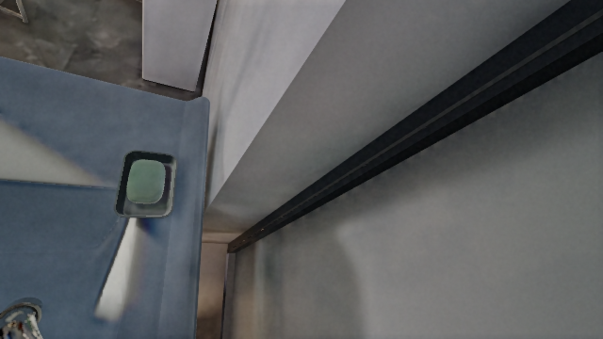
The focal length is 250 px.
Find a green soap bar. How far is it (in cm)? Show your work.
Pixel: (142, 178)
Edges: (145, 160), (145, 203)
Apparent size = 203 - 160 = 43 px
True size ≈ 8.2 cm
Distance = focal length · true size / apparent size = 250 · 8.2 / 43 = 47.7 cm
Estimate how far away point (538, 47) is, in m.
0.174
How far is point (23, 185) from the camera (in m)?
0.388
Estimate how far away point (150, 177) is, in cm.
45.0
